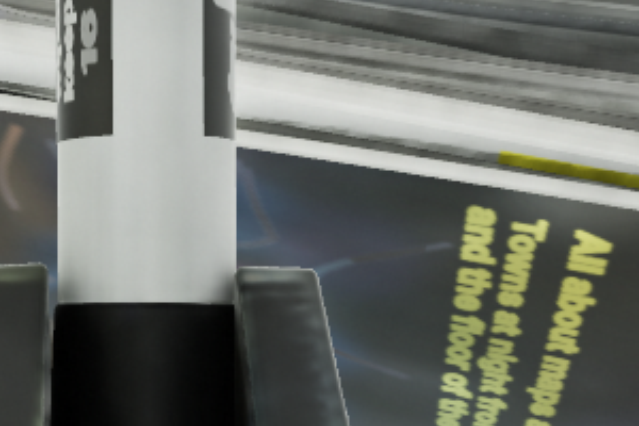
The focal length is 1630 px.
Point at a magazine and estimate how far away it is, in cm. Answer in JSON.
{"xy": [620, 88], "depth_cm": 28.9}
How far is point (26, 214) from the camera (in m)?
0.336
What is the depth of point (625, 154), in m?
0.279
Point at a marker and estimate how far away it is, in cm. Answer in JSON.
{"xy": [126, 231], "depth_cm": 13.6}
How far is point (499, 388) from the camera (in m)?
0.342
